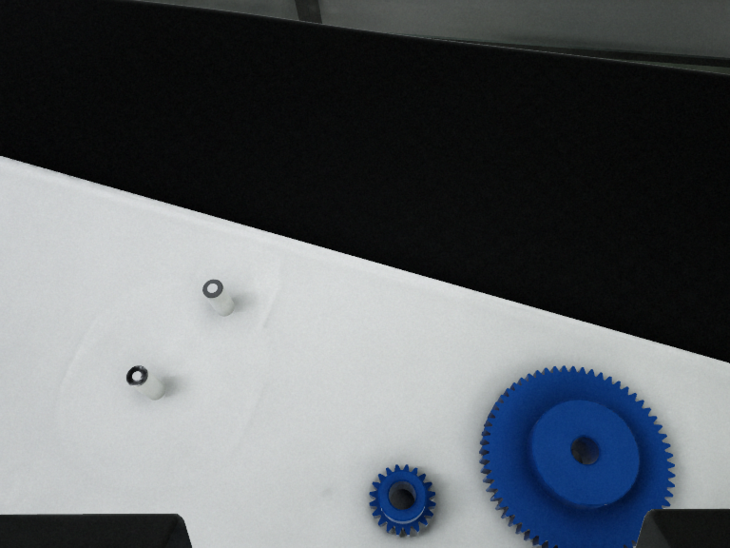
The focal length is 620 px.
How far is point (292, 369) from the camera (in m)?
0.234
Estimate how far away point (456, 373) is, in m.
0.230
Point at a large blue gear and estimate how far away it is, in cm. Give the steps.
Location: (512, 460)
Endpoints: (482, 456), (672, 456)
Size in pixels = 672 - 482 = 190 px
Physical size ~ 6.2 cm
Depth = focal length * physical size / size in pixels = 620 * 6.2 / 190 = 20.2 cm
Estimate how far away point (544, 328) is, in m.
0.236
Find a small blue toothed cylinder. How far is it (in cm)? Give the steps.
Location: (392, 516)
Endpoints: (402, 469), (402, 529)
Size in pixels = 529 - 469 = 60 px
Physical size ~ 2.0 cm
Depth = focal length * physical size / size in pixels = 620 * 2.0 / 60 = 20.7 cm
